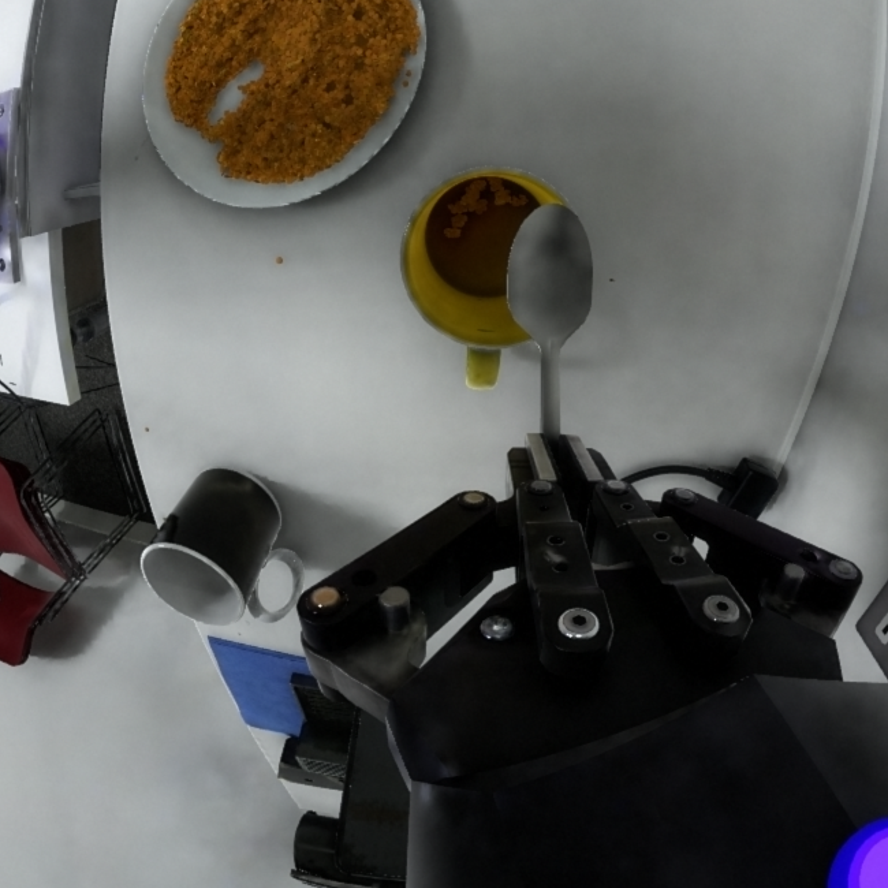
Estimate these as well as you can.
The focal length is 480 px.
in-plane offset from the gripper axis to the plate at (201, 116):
20.1 centimetres left, then 17.1 centimetres up
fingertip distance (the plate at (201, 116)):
29.7 centimetres
